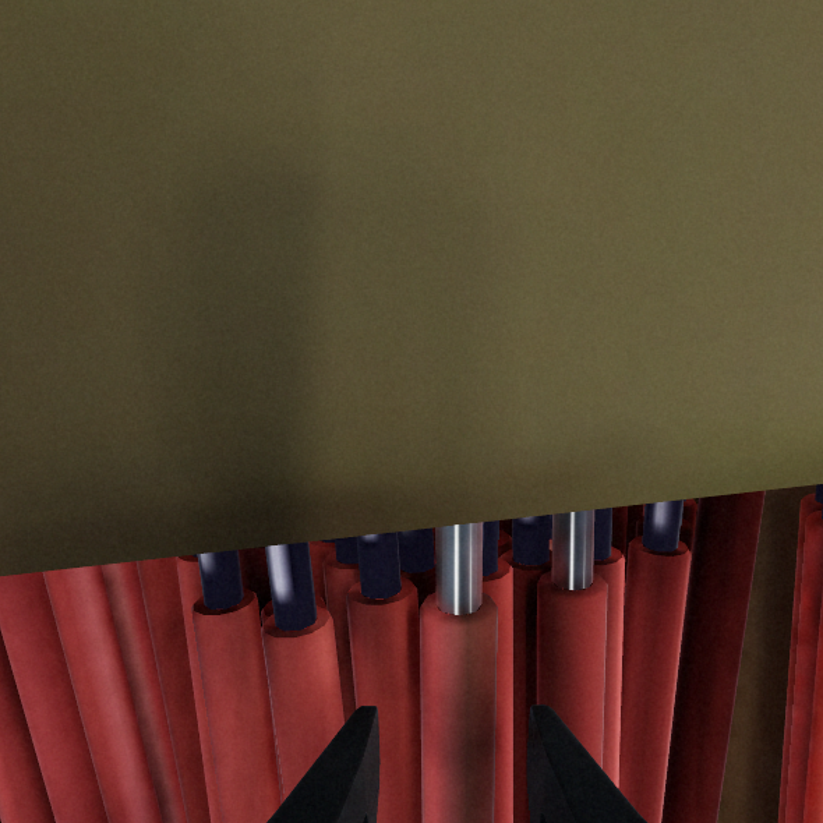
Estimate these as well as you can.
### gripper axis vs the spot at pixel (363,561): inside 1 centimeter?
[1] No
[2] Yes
[1]

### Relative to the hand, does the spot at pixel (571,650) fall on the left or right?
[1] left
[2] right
[2]

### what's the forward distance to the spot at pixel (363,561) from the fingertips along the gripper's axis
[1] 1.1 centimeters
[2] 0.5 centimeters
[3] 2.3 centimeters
[3]

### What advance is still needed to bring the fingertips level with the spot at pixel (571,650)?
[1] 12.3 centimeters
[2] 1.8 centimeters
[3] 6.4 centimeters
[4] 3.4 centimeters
[2]

